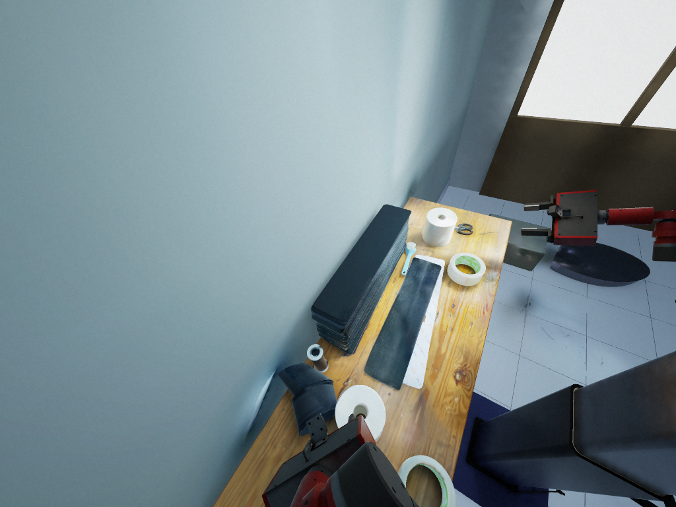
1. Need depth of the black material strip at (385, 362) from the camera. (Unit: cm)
67.3 cm
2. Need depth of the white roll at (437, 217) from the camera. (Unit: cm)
87.6 cm
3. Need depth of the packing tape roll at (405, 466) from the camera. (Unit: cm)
49.8 cm
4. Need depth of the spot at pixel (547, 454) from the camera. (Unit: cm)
63.1 cm
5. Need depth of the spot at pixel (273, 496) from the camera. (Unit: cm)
31.8 cm
